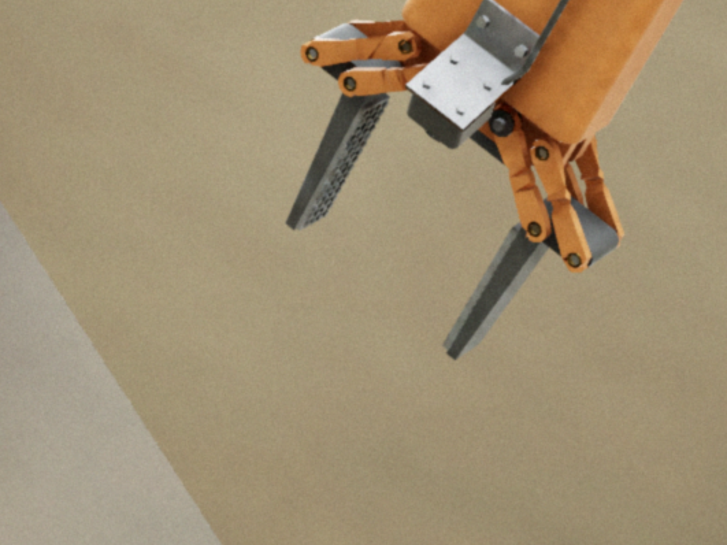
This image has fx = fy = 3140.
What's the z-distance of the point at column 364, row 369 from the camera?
approximately 2.73 m

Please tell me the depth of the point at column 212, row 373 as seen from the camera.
approximately 2.68 m

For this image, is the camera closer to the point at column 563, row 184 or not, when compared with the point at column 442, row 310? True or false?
true

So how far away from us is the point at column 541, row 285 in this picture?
approximately 2.87 m

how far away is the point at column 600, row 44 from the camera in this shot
approximately 1.12 m

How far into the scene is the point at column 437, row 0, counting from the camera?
approximately 1.15 m

